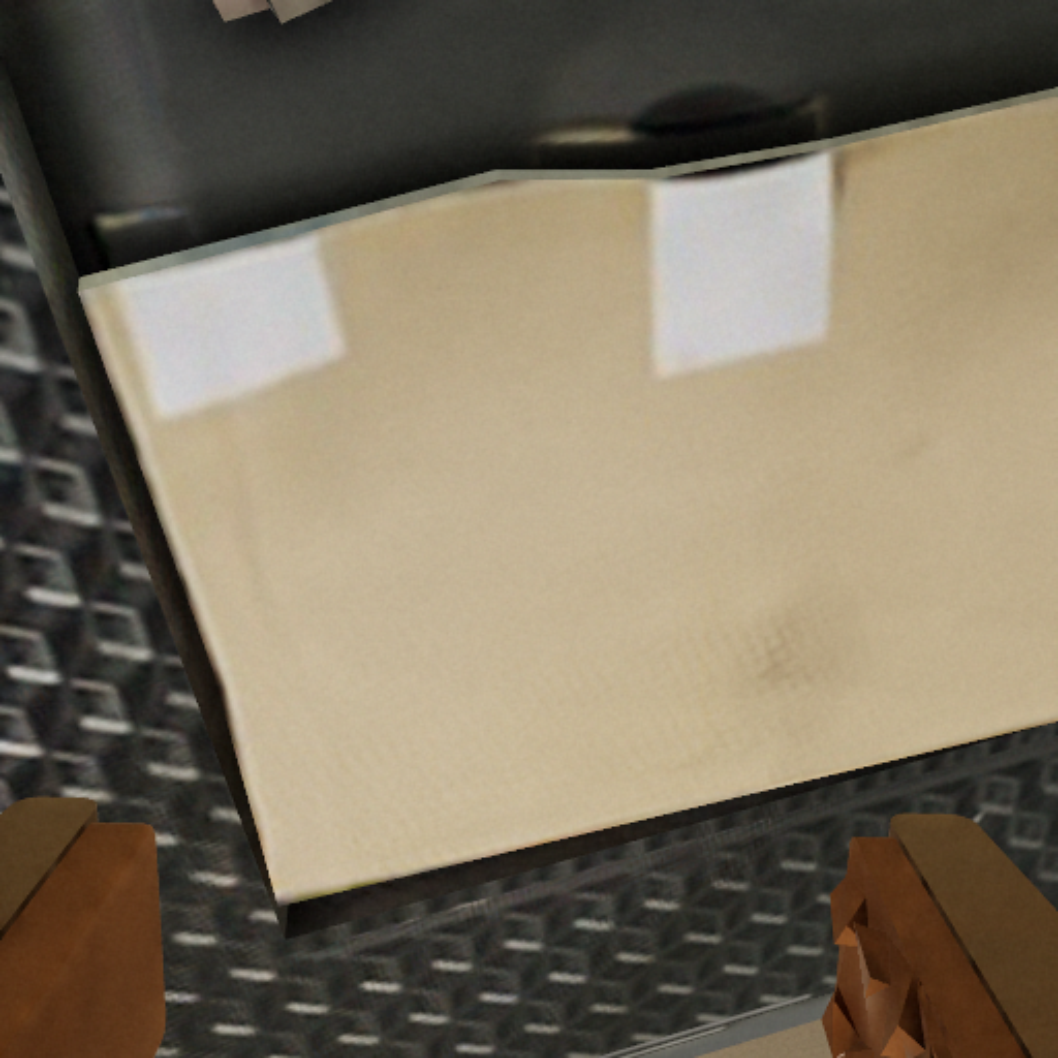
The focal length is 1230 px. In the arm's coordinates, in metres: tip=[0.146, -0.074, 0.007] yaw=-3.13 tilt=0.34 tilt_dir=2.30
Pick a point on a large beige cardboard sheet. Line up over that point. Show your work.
Large beige cardboard sheet: pixel (513, 441)
Spot straight below the gripper: (376, 476)
Offset right in the picture ≈ 0.013 m
Offset up in the picture ≈ 0.002 m
Picture right, in the arm's axes = (cos(yaw), sin(yaw)) = (cos(-3.13), sin(-3.13)) = (-1.000, -0.012)
Picture up, in the arm's axes = (-sin(yaw), cos(yaw)) = (0.012, -1.000)
Move = offset right · picture right + offset up · picture up = 0.013 · (-1.000, -0.012) + 0.002 · (0.012, -1.000) = (-0.013, -0.002) m
Target = tip + move = (0.146, -0.074) + (-0.013, -0.002) = (0.133, -0.076) m
Length of the move = √((-0.013)² + (-0.002)²) = 0.013 m
Already lined up (within 0.02 m)? 0.013 < 0.02, so yes
